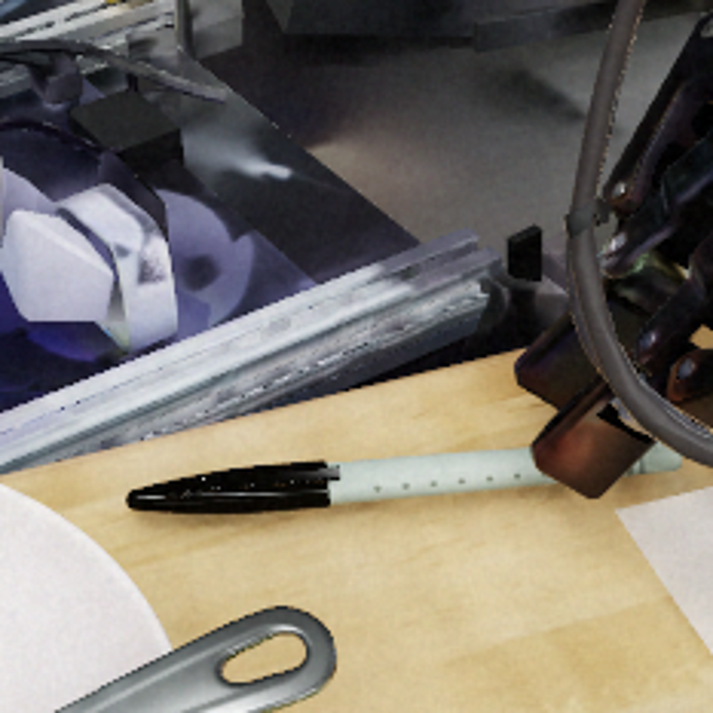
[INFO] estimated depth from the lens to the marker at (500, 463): 435 millimeters
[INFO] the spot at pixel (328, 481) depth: 431 millimeters
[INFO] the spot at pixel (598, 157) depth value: 318 millimeters
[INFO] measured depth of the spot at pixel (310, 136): 2333 millimeters
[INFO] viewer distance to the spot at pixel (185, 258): 713 millimeters
